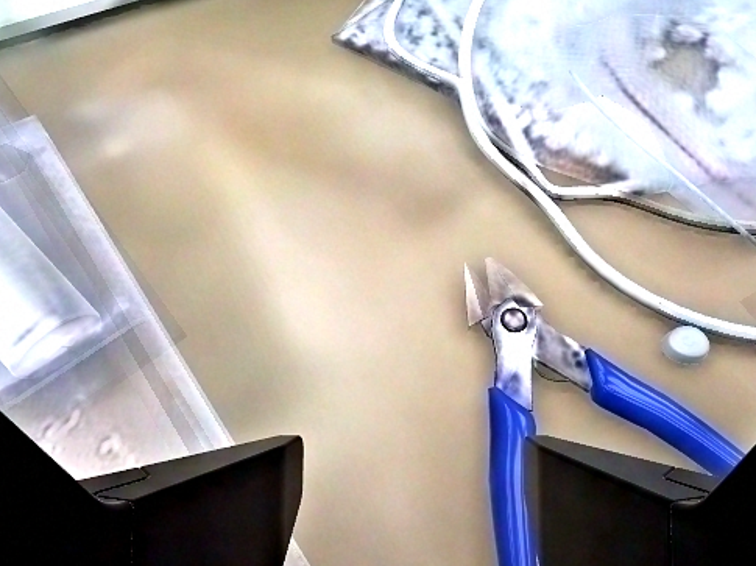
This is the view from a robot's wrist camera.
- what's the side-to-side gap from the fingers to the blue handled pliers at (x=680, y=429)
Roughly is fine.
- Right: 0.08 metres.
- Work out where to send the fingers, relative to themselves, to reach the small white cap. Roughly is fine.
- Right: 0.10 metres; up: 0.00 metres; forward: 0.11 metres.
- The white cord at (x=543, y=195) is the target. How far do I shift sideways and vertically to align? Roughly is fine.
- Right: 0.05 metres; up: 0.06 metres.
- Based on the wrist camera, what up or down move of the end effector aligns it with the surface at (x=53, y=22)? Roughly is fine.
- Up: 0.16 metres.
- find the forward offset of the white cord from the fingertips along the tool axis
Roughly is fine.
- About 0.14 metres.
- Left or right of the gripper: the surface at (x=53, y=22)?
- Left.
- If the hand keeps moving straight where it points, how far until the fingertips are level with the blue handled pliers? Roughly is fine.
- About 0.09 metres.
